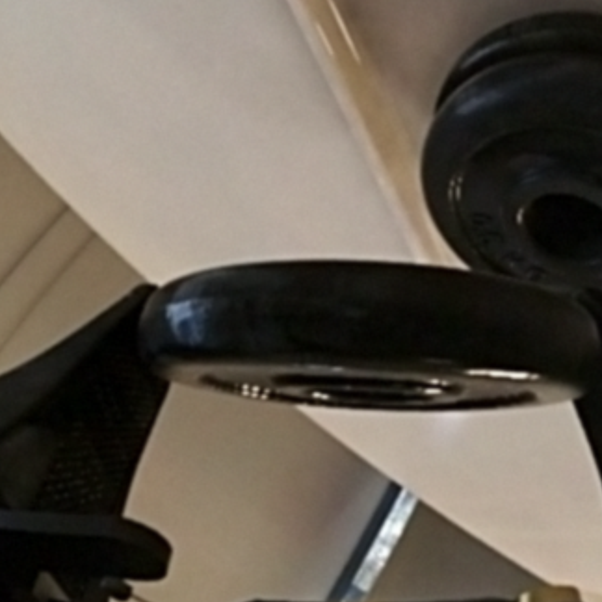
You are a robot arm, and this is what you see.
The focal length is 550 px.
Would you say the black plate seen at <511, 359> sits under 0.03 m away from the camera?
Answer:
No
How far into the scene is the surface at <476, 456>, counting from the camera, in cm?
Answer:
About 43.4 cm.
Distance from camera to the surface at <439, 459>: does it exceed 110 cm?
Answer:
No
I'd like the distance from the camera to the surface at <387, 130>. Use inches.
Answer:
7.0 in or so.
